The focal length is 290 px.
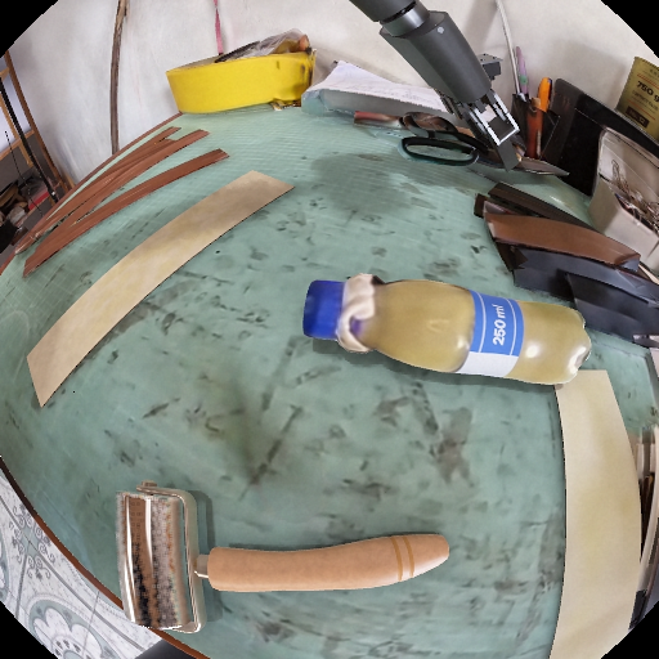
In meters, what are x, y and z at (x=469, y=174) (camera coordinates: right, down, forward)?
(0.170, -0.189, 0.296)

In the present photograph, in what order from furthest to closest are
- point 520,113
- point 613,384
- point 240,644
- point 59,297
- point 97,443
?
point 520,113 → point 59,297 → point 613,384 → point 97,443 → point 240,644

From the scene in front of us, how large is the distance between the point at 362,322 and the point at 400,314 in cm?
1.9

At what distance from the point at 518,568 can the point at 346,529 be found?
0.107 meters

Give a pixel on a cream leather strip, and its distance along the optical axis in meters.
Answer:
[92, 321], 0.181 meters

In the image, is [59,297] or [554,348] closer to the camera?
[554,348]

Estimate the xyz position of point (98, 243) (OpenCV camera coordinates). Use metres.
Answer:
(-0.241, -0.089, 0.232)

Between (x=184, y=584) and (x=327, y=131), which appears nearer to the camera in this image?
(x=184, y=584)

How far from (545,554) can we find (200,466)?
0.210 metres

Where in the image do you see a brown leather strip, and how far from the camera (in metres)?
(527, 225), 0.225 metres

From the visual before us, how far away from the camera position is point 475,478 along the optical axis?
135 mm

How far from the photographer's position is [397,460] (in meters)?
0.142

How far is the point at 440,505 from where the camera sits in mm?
128

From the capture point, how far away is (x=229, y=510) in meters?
0.126

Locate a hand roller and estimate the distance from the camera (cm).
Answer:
[162, 523], 9.6 cm

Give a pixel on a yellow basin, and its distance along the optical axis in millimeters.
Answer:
[207,79], 347 millimeters

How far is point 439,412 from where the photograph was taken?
155 millimetres

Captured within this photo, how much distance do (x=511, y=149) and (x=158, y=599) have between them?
1.494ft

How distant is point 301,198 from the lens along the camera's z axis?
253 mm

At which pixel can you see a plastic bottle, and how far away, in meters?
(532, 340), 0.130 meters

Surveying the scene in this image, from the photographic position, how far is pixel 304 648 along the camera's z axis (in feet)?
0.281

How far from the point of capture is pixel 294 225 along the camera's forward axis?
232 mm
